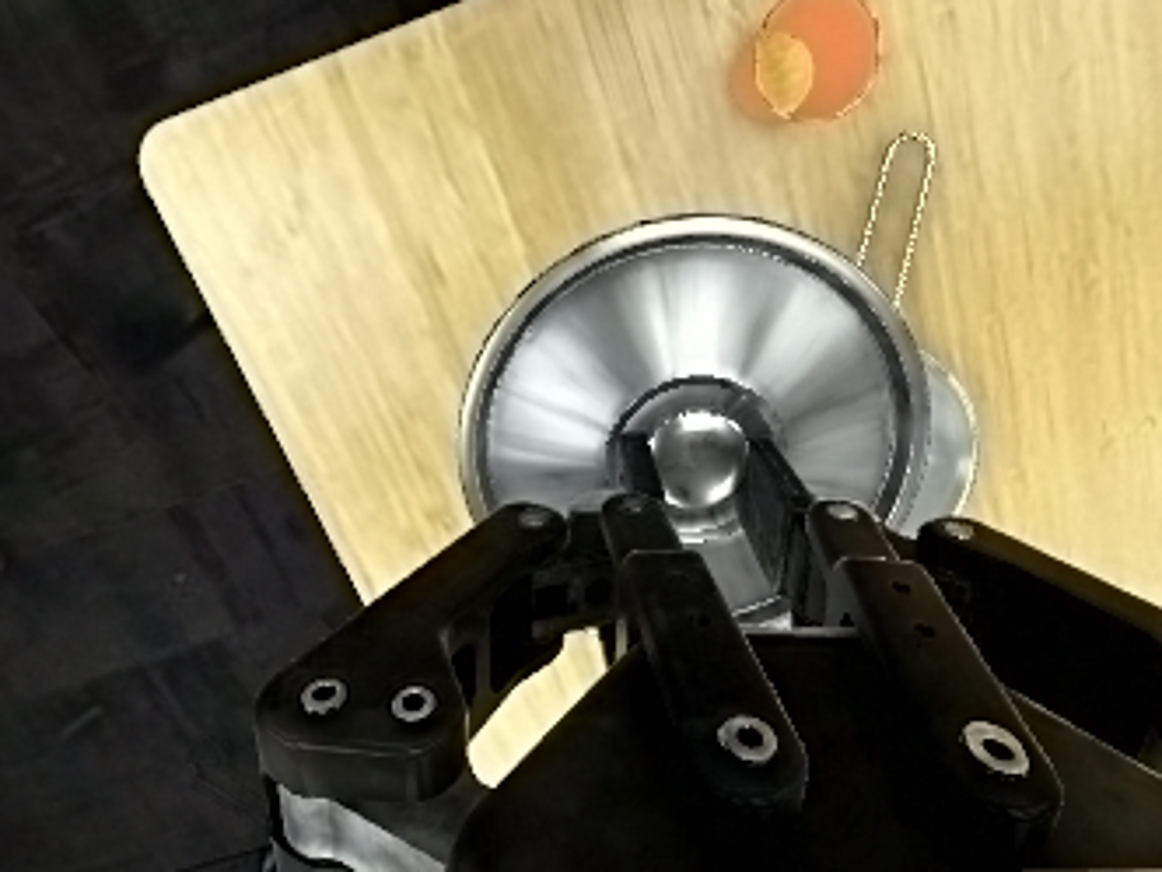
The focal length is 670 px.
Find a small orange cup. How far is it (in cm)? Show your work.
Position in the image: (820, 26)
Edge pixels: (766, 16), (855, 104)
Size in the image = sqrt((855 - 766)^2 + (104 - 16)^2) = 125 px
Actual size ≈ 4.2 cm
Depth = focal length * actual size / size in the image = 670 * 4.2 / 125 = 22.5 cm
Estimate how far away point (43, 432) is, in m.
1.10
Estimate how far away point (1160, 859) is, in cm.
6.4
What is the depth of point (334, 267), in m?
0.29
